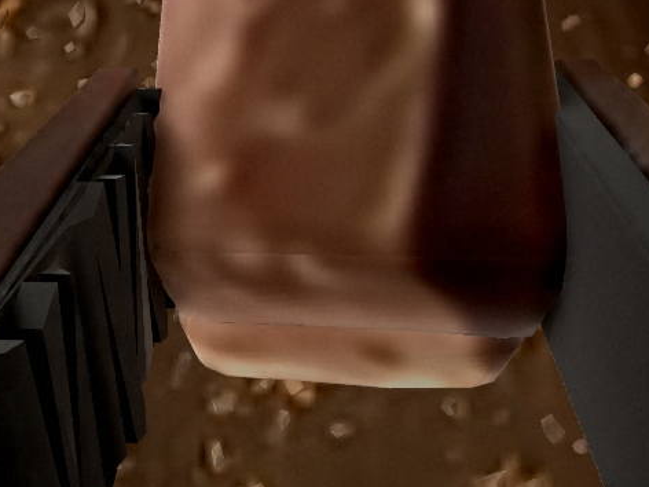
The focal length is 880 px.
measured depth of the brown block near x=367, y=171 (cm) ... 7.1
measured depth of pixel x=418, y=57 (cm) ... 7.4
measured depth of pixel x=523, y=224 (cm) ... 6.8
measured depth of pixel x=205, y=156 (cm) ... 7.3
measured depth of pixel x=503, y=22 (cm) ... 7.4
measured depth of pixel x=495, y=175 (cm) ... 7.0
